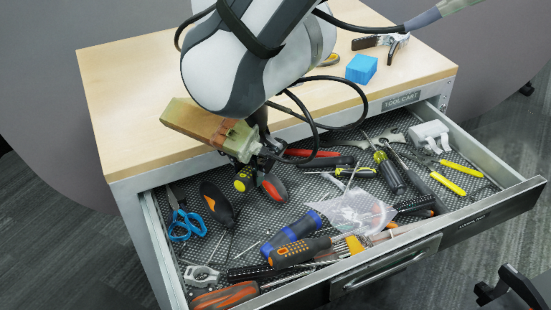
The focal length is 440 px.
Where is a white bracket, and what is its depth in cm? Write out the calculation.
Pixel: (430, 133)
Opposite edges: (412, 144), (447, 133)
Apparent span = sqrt((447 - 412)^2 + (144 - 133)^2) = 37 px
Physical span ≈ 7.0 cm
Distance from the camera = focal length * physical span / apparent span = 440 * 7.0 / 37 = 83.2 cm
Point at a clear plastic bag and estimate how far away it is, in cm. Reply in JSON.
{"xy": [366, 205], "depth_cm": 75.0}
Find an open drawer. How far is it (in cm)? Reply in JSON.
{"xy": [427, 240], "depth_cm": 67.5}
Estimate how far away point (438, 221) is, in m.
0.686
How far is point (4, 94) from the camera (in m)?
1.204
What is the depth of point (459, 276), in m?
1.516
